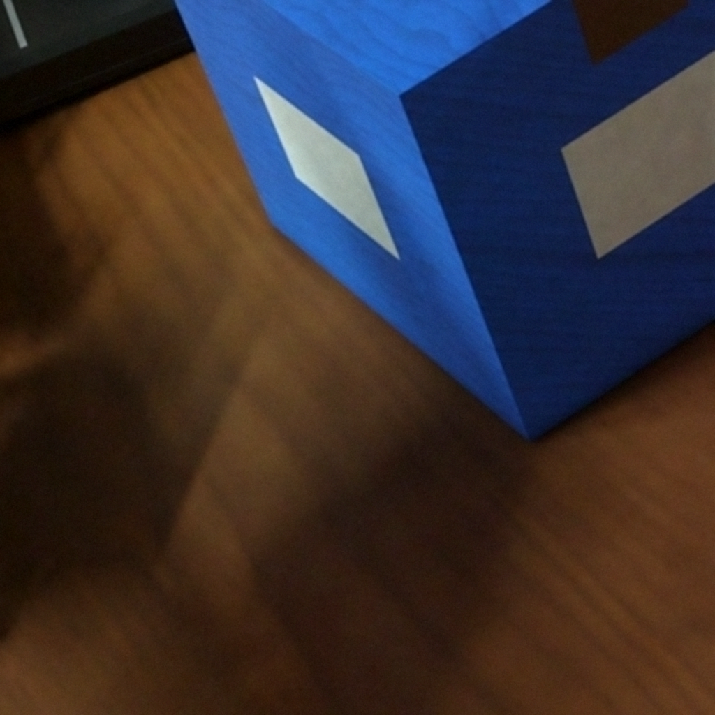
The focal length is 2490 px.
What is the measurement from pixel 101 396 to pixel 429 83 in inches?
7.34

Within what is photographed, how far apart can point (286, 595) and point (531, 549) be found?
6.5 cm

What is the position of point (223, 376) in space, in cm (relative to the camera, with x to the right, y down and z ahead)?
(-3.9, 0.6, 72.0)

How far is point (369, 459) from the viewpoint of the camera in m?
0.67

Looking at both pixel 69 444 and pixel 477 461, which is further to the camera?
pixel 69 444

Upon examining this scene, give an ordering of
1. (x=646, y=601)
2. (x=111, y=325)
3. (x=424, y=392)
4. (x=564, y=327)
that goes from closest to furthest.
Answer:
(x=646, y=601), (x=564, y=327), (x=424, y=392), (x=111, y=325)

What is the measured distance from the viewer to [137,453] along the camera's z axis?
0.71 meters

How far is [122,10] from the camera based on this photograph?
85.5 cm

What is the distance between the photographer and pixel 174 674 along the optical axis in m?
0.63

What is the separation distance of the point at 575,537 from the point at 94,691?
129mm

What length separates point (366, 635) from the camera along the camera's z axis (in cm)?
62.1

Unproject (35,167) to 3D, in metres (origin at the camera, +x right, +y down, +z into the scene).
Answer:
(-0.109, -0.064, 0.840)

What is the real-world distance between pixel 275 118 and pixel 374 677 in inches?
6.72

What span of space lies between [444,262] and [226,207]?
0.553 feet

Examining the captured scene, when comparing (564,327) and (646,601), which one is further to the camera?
(564,327)

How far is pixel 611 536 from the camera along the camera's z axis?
0.62 meters

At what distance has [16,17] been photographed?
2.863ft

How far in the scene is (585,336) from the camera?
648mm

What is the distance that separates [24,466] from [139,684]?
0.11 metres

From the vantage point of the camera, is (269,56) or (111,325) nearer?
(269,56)

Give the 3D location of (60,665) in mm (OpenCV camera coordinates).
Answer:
(-78, 80, 649)

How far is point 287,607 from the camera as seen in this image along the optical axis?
2.094 feet

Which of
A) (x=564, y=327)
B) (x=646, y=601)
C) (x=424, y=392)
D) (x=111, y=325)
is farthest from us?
(x=111, y=325)
